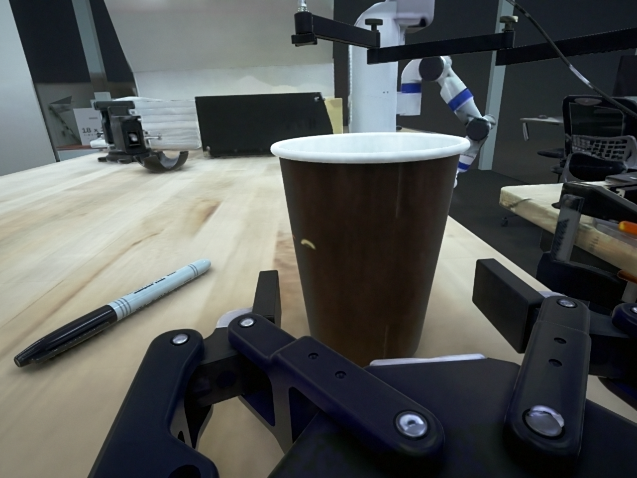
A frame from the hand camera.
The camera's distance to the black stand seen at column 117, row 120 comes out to 86.9 centimeters.
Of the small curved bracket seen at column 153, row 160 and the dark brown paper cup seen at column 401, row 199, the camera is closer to the dark brown paper cup.
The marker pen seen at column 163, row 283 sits 25.2 centimeters from the camera.
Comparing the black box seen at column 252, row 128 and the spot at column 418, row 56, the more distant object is the black box seen at column 252, row 128.
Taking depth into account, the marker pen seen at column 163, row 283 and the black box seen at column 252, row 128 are 71.8 centimeters apart.
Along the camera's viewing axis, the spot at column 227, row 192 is 55.5 centimeters out.
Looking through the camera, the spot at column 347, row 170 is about 13.2 centimeters away.
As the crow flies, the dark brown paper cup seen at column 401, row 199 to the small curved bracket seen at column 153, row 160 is 69.9 centimeters.
